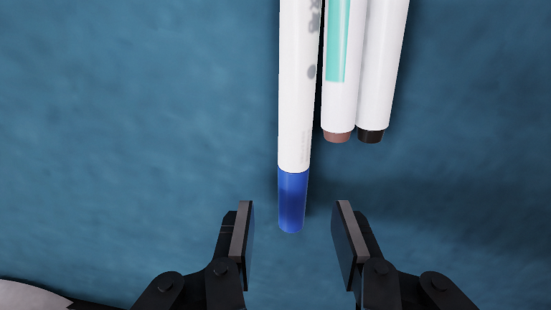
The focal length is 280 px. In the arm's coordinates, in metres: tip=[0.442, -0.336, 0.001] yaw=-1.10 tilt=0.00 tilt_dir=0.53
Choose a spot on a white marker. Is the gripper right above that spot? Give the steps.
White marker: pixel (347, 35)
Going straight down, the gripper lands at: (292, 205)
Gap right in the picture ≈ 0.019 m
Gap up in the picture ≈ 0.086 m
Picture right, in the arm's axes = (cos(yaw), sin(yaw)) = (cos(-1.10), sin(-1.10)) = (0.454, -0.891)
Picture up, in the arm's axes = (-sin(yaw), cos(yaw)) = (0.891, 0.454)
Move = gap right × picture right + gap up × picture up = 0.019 × (0.454, -0.891) + 0.086 × (0.891, 0.454) = (0.085, 0.022) m
Goal = tip + move = (0.442, -0.336) + (0.085, 0.022) = (0.527, -0.314) m
Length of the move = √(0.085² + 0.022²) = 0.088 m
Lined up (within 0.02 m)? 0.088 ≥ 0.02, so no
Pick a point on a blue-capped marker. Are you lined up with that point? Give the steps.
Blue-capped marker: pixel (299, 48)
Going straight down, the gripper lands at: (292, 205)
Gap right in the picture ≈ 0.000 m
Gap up in the picture ≈ 0.081 m
Picture right, in the arm's axes = (cos(yaw), sin(yaw)) = (cos(-1.10), sin(-1.10)) = (0.454, -0.891)
Picture up, in the arm's axes = (-sin(yaw), cos(yaw)) = (0.891, 0.454)
Move = gap right × picture right + gap up × picture up = 0.000 × (0.454, -0.891) + 0.081 × (0.891, 0.454) = (0.072, 0.037) m
Goal = tip + move = (0.442, -0.336) + (0.072, 0.037) = (0.514, -0.299) m
Length of the move = √(0.072² + 0.037²) = 0.081 m
Lined up (within 0.02 m)? 0.081 ≥ 0.02, so no
